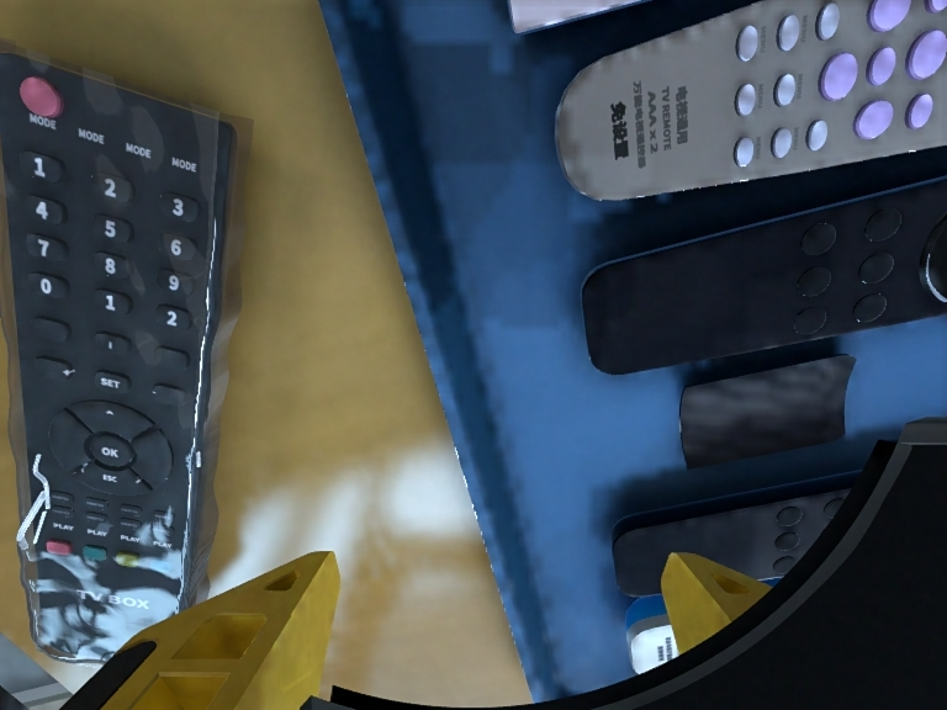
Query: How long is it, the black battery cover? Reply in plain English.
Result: Tip to tip, the black battery cover measures about 58 mm.
